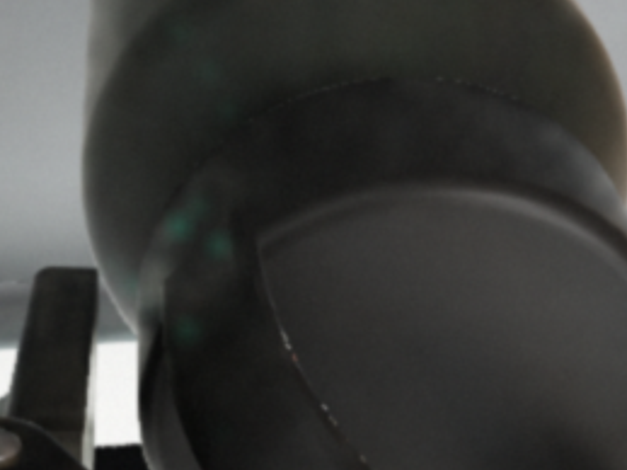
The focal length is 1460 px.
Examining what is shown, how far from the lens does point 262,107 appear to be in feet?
0.557

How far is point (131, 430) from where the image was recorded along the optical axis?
0.468 meters

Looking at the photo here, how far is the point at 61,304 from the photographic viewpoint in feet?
0.478

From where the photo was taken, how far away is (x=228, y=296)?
0.140 metres

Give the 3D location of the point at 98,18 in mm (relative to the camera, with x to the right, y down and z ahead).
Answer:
(-31, -32, 212)

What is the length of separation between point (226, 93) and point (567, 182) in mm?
43

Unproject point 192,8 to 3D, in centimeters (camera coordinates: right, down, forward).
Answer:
(-1.5, -2.8, 17.9)

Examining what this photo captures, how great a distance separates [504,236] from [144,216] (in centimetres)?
5.2

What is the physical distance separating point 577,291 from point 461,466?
25mm

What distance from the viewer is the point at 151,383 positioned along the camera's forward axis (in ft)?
0.503

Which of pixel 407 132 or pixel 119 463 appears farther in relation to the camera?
pixel 119 463

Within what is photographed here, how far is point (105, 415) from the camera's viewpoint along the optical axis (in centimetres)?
46.4

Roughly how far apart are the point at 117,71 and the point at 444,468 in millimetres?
65

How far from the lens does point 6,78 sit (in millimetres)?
395

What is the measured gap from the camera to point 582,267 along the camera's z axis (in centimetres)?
15.0

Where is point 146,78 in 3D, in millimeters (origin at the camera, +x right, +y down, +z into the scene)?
(-21, -19, 180)

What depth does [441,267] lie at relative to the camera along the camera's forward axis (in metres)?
0.148

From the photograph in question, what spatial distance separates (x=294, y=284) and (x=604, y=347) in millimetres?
34
